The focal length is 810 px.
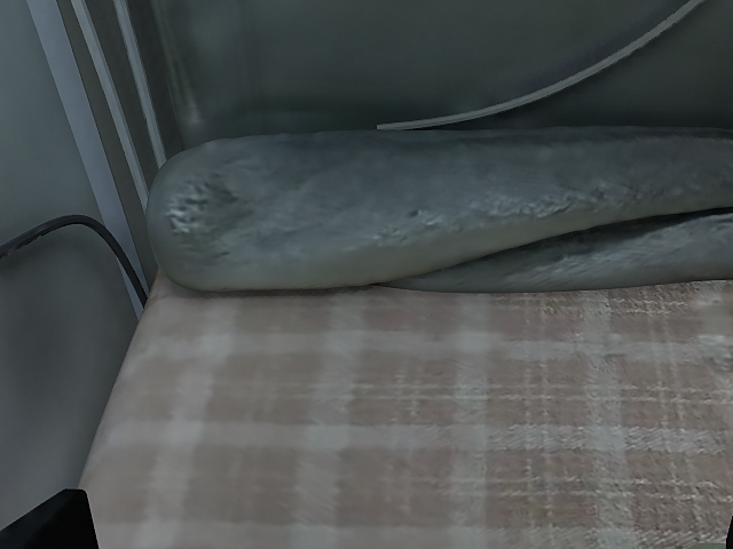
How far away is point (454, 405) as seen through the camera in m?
0.300

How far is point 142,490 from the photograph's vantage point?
10.98 inches

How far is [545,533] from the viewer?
0.878 feet

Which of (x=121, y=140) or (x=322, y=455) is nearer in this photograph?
(x=322, y=455)

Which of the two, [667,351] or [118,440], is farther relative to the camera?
[667,351]

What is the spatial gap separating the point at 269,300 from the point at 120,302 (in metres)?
0.170

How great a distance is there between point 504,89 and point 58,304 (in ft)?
0.750

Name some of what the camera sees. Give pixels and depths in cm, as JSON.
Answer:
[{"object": "white cable", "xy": [647, 38], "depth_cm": 29.8}]

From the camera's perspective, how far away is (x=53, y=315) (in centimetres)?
37.9

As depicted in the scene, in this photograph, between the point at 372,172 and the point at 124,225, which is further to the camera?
the point at 124,225

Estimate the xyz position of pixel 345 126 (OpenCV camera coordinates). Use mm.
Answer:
(-9, -65, 356)

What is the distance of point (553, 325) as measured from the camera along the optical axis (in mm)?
323

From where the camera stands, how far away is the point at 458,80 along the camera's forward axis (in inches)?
13.03

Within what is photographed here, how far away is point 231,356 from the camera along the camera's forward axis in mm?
316

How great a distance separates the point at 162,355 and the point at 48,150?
0.121 meters

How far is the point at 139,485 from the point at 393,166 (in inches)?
5.81

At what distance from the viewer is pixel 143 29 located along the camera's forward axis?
13.02 inches

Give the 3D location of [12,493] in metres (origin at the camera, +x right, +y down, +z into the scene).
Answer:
(-0.151, 0.094, 0.345)
